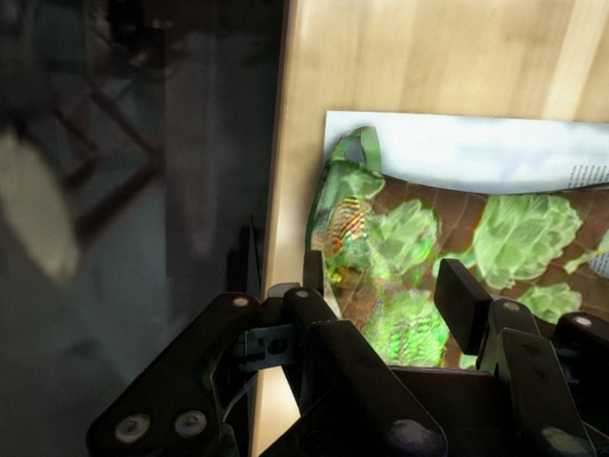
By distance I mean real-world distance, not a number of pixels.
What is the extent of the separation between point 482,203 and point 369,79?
0.111m

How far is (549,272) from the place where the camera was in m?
0.285

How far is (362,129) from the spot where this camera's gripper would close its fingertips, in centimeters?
11.1

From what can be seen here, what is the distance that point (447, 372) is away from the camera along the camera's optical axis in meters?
0.094

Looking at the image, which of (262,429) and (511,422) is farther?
(262,429)

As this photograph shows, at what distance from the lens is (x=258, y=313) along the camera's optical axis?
113 mm

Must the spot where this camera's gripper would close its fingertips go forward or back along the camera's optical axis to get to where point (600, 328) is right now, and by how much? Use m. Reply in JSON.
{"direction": "back", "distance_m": 0.058}

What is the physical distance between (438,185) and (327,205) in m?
0.091

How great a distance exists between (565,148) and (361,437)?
0.288m

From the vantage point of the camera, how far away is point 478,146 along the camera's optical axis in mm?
267

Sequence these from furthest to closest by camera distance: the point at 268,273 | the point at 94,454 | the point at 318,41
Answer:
the point at 268,273
the point at 318,41
the point at 94,454

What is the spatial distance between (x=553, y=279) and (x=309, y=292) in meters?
0.249

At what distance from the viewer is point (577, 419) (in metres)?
0.072

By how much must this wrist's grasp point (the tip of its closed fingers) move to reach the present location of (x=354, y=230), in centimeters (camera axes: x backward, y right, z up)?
(-7.4, 0.0, 1.8)

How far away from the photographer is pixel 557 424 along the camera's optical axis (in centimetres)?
7.0

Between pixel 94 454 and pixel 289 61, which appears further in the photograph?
pixel 289 61

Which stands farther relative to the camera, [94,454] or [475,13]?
[475,13]

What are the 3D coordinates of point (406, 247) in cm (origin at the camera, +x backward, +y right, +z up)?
(-26.3, 6.9, -1.3)

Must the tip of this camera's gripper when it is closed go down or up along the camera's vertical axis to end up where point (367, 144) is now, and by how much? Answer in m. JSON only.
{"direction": "up", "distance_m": 0.071}

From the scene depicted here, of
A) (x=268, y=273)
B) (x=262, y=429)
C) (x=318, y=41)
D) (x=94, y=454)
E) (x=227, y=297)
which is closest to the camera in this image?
(x=94, y=454)

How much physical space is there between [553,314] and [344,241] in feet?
0.598

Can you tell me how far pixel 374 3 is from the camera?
0.750 ft

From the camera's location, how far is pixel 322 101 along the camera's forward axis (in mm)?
243

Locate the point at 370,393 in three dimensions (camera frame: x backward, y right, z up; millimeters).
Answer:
(-75, 13, -32)

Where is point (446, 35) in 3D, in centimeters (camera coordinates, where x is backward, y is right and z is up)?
(-24.1, 8.8, 12.0)

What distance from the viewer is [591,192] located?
0.274 meters
